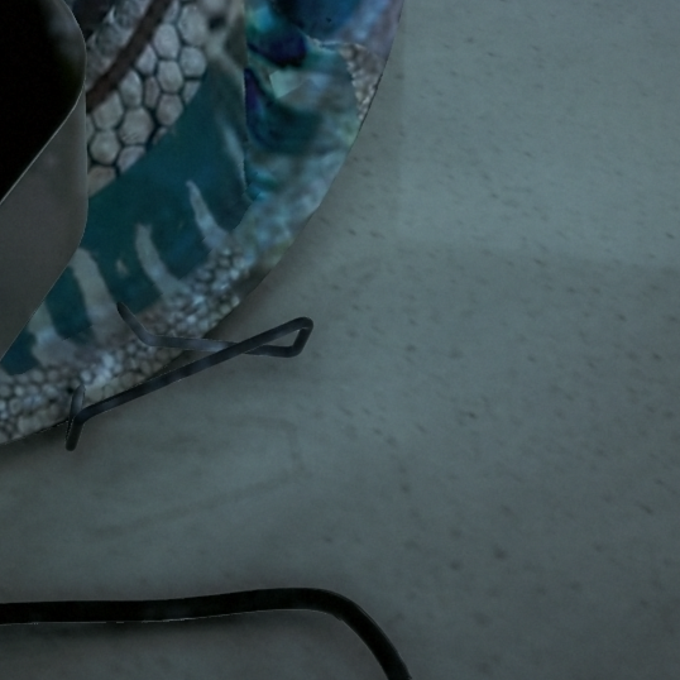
Q: If I'm looking through this camera, how far away is the spot at pixel x=128, y=139? Use a full sentence.
A: The camera sees the spot at pixel x=128, y=139 at a depth of 70.1 cm.
Q: Relative to the camera, is the spot at pixel x=258, y=607 farther off than the spot at pixel x=202, y=243?
A: No.
Q: If I drew a straight line from the plate stand at x=303, y=326 to the power cord at x=188, y=606, how long would it be? Use a full sentence.
A: In the real scene, the plate stand at x=303, y=326 and the power cord at x=188, y=606 are separated by 10.3 cm, point to point.
Q: what is distance between the spot at pixel x=124, y=330 and the spot at pixel x=197, y=42
Reply in plain English.
A: Straight-line distance, the spot at pixel x=124, y=330 to the spot at pixel x=197, y=42: 10.6 cm.
Q: The plate stand at x=303, y=326 is how far from the camera? Use a full sentence.
A: The image puts the plate stand at x=303, y=326 at a depth of 67.1 cm.
Q: Which one is more distant from the lens: the spot at pixel x=124, y=330 or the spot at pixel x=5, y=127? Use a full sentence.
A: Of the spot at pixel x=124, y=330 and the spot at pixel x=5, y=127, the camera is farther from the spot at pixel x=124, y=330.
Q: Please compute the straight-line distance between the spot at pixel x=258, y=607 and the spot at pixel x=5, y=127. Use a full sentence.
A: The direct distance between the spot at pixel x=258, y=607 and the spot at pixel x=5, y=127 works out to 38.0 cm.
